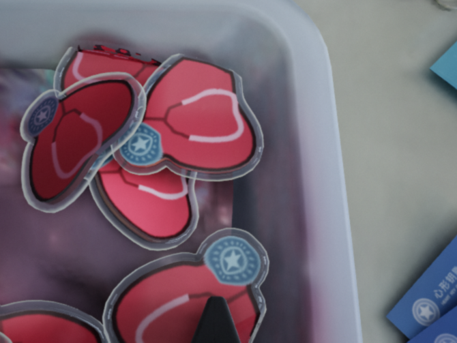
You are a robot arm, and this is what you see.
The in-plane displacement between the gripper axis and the loose red heart @ column 182, row 95 amounts to 0.014 m to the left and 0.049 m up.
Distance from the fingertips to the spot at pixel column 7, row 257: 0.075 m.
Using the gripper's own axes, the move from the fingertips to the spot at pixel column 30, row 248 is 0.065 m to the left, 0.006 m up and 0.021 m forward.
